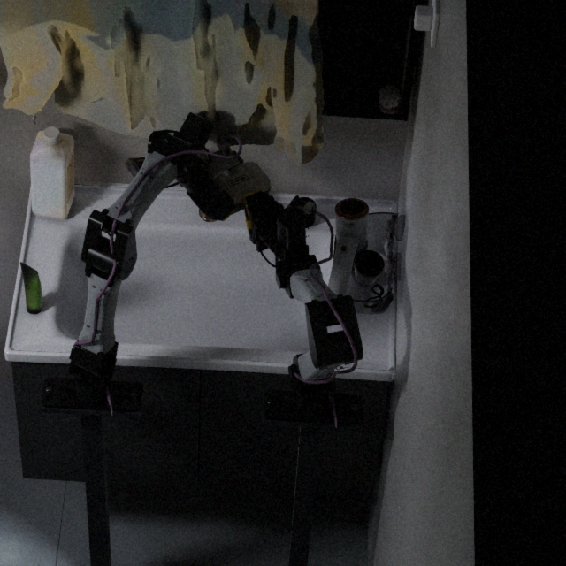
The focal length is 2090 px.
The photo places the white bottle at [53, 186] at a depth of 454 cm.
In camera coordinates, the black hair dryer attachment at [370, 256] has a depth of 445 cm.
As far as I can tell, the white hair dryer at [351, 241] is 439 cm from the camera.
